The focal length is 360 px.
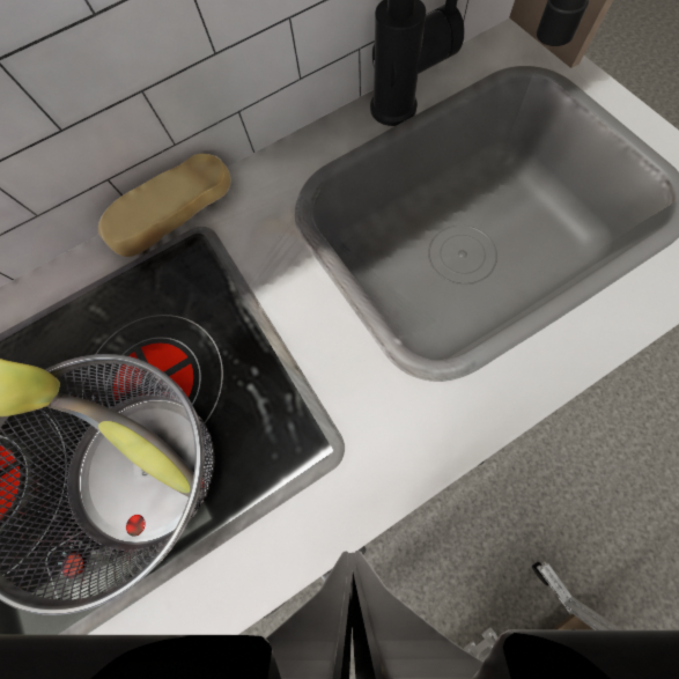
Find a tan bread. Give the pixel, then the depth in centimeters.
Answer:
[138,207], 24.6 centimeters

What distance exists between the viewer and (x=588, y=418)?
0.842m

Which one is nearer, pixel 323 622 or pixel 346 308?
pixel 323 622

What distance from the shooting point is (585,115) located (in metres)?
0.272

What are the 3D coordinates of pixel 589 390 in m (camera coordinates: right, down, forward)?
(0.611, 0.124, 0.862)

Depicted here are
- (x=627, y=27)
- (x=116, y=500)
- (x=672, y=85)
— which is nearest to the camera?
(x=116, y=500)

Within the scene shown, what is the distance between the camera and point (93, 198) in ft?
0.816

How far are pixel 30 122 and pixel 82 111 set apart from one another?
26mm

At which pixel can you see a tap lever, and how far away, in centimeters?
(456,41), 25.3 centimeters

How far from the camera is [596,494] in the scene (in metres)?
0.788

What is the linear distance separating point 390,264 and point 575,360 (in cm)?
16.3

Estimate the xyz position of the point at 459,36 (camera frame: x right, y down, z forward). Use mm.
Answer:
(83, -209, 252)

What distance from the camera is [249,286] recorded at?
249 millimetres

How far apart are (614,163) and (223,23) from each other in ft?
0.931

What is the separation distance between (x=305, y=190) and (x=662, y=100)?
1500 mm

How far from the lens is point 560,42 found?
0.183m

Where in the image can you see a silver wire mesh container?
(105, 500)

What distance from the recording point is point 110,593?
14.4 centimetres

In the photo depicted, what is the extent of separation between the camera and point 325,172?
0.267 meters

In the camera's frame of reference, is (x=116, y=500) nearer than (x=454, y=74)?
Yes
